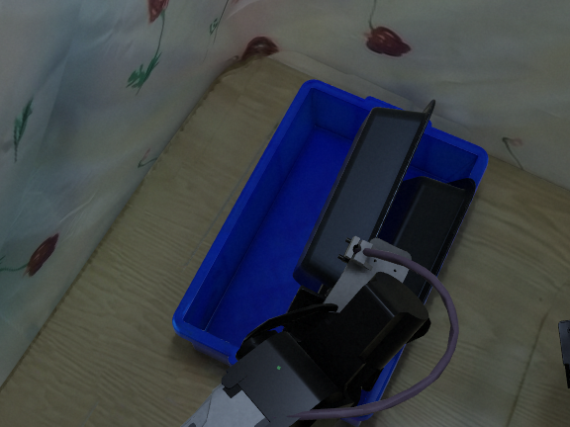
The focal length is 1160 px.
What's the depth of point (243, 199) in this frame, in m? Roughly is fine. Approx. 1.37 metres.
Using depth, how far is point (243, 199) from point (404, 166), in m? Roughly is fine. Approx. 0.26 metres.
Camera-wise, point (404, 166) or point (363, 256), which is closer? Point (363, 256).
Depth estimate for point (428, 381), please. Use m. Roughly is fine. Approx. 0.89 metres.
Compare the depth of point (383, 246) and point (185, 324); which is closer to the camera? Point (383, 246).
